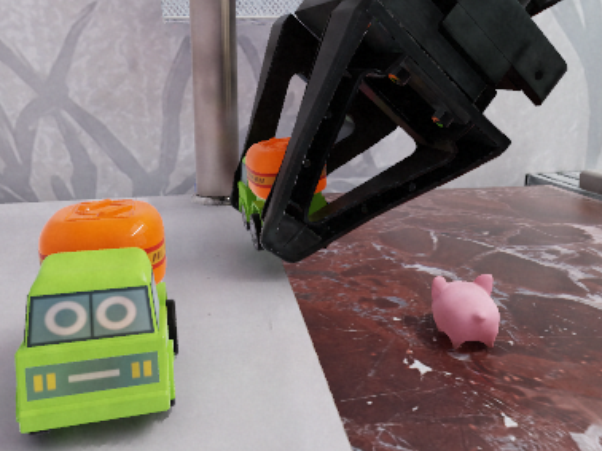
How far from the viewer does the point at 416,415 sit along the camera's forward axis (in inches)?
8.24

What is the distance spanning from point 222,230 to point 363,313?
109 mm

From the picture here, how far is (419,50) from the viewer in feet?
0.468

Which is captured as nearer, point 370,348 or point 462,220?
point 370,348

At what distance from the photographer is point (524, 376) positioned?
0.232 m

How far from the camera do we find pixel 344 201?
6.69 inches

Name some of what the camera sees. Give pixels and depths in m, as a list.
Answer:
- pink toy (464, 321): 0.250 m

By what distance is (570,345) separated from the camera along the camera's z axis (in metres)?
0.258

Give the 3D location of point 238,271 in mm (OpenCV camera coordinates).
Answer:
(-21, 16, 183)

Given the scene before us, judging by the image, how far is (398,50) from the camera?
144 millimetres

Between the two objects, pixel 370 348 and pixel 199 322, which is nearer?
pixel 199 322

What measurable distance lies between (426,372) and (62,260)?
0.182 meters

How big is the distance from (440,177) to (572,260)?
26.6 centimetres

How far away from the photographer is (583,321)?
28.3cm

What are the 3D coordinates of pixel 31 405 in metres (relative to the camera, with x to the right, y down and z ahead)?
(-0.045, 0.031, 0.093)

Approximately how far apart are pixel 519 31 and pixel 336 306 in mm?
200

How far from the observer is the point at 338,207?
0.552ft
